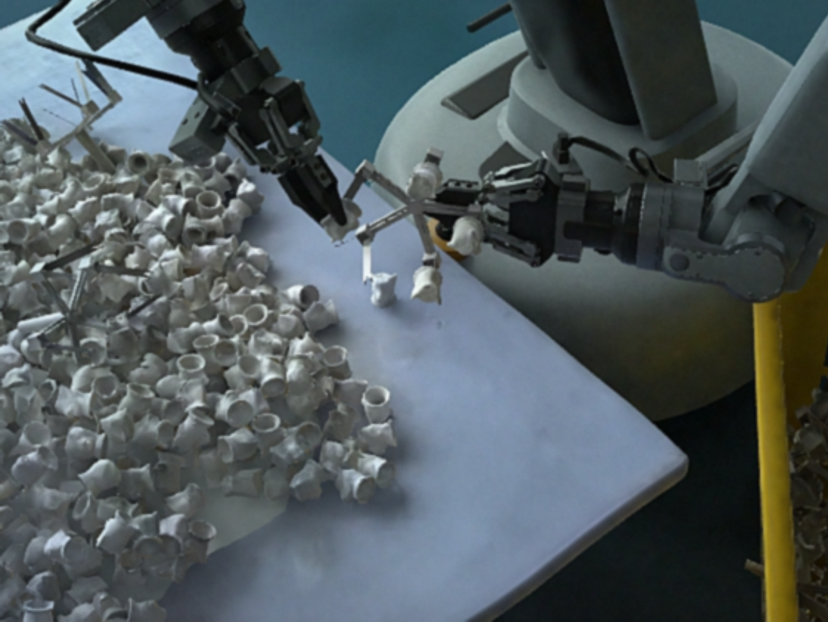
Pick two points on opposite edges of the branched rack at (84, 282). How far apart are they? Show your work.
True span: about 11.9 cm
Edges: (33, 351), (114, 242)
Span in pixels = sqrt((114 - 33)^2 + (351 - 242)^2) = 136 px
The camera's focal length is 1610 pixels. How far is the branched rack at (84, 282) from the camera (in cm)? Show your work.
Distance = focal length * true span / span in pixels = 1610 * 11.9 / 136 = 140.9 cm
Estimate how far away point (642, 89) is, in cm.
176.9
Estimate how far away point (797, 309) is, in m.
1.787
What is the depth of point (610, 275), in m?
1.811
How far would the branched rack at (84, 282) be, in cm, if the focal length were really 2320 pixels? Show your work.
Distance = focal length * true span / span in pixels = 2320 * 11.9 / 136 = 203.0 cm
